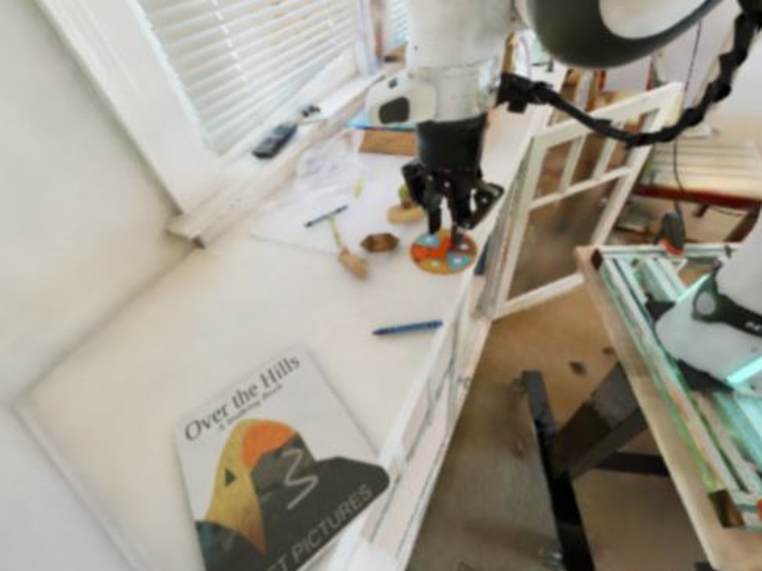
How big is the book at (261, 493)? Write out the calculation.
True size ~ 18.3 cm
Opposite edges: (203, 406), (309, 564)
Size in pixels = sqrt((309 - 203)**2 + (564 - 406)**2) = 190 px
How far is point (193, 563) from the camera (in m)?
0.272
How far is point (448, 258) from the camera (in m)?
0.458
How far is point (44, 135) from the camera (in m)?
0.388
